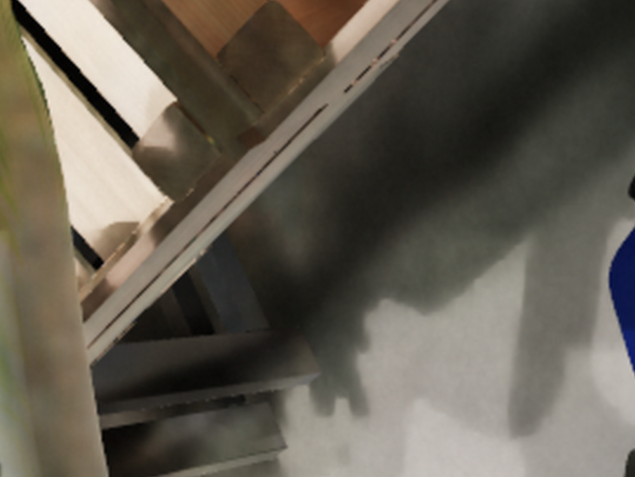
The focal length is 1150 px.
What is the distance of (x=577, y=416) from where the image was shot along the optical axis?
34.39 inches

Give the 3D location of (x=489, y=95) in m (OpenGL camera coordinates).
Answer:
(0.139, 0.116, -0.924)

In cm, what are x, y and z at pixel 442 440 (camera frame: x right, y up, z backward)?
(10.4, -16.7, -96.1)

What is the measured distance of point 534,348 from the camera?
89.8 cm

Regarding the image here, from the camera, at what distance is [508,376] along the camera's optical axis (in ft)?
3.002

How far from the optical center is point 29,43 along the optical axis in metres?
0.589

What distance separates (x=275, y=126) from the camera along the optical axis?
383 mm

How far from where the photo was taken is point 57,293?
0.302 metres

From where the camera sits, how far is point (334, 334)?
3.424 feet

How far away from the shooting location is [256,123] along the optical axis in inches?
15.17

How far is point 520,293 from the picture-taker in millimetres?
906
